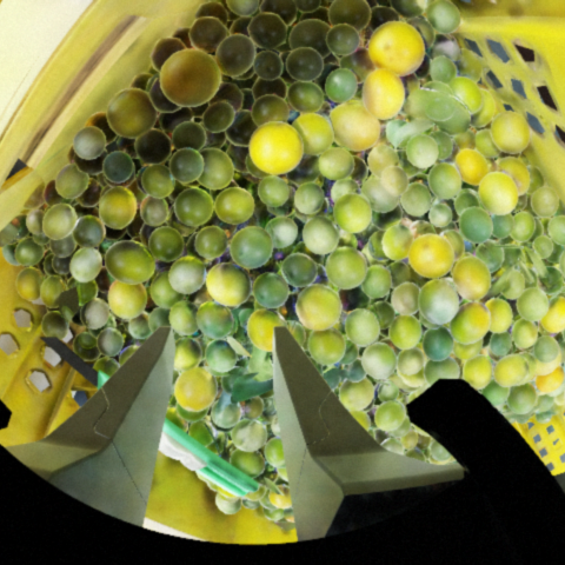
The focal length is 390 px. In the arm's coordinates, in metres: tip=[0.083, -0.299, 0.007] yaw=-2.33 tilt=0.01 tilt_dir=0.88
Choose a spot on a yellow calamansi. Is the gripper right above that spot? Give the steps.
Yellow calamansi: at (126, 298)
Spot straight below the gripper: (236, 221)
Error right in the image: about -0.066 m
Error up in the image: about -0.046 m
Image right, in the arm's axes = (cos(yaw), sin(yaw)) = (cos(-2.33), sin(-2.33)) = (-0.688, -0.725)
Image up, in the arm's axes = (-sin(yaw), cos(yaw)) = (0.725, -0.688)
Move = error right * image right + error up * image up = -0.066 * (-0.688, -0.725) + (-0.046) * (0.725, -0.688) = (0.012, 0.079) m
Target = tip + move = (0.083, -0.299) + (0.012, 0.079) = (0.095, -0.220) m
Distance to move = sqrt(0.012^2 + 0.079^2) = 0.080 m
Lined up (within 0.02 m)? 0.080 >= 0.02, so no
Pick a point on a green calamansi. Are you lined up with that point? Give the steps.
Green calamansi: at (364, 327)
Spot straight below the gripper: (236, 221)
Error right in the image: about 0.069 m
Error up in the image: about -0.051 m
Image right, in the arm's axes = (cos(yaw), sin(yaw)) = (cos(-2.33), sin(-2.33)) = (-0.688, -0.725)
Image up, in the arm's axes = (-sin(yaw), cos(yaw)) = (0.725, -0.688)
Move = error right * image right + error up * image up = 0.069 * (-0.688, -0.725) + (-0.051) * (0.725, -0.688) = (-0.084, -0.015) m
Target = tip + move = (0.083, -0.299) + (-0.084, -0.015) = (-0.001, -0.314) m
Distance to move = sqrt((-0.084)^2 + (-0.015)^2) = 0.085 m
Lined up (within 0.02 m)? 0.085 >= 0.02, so no
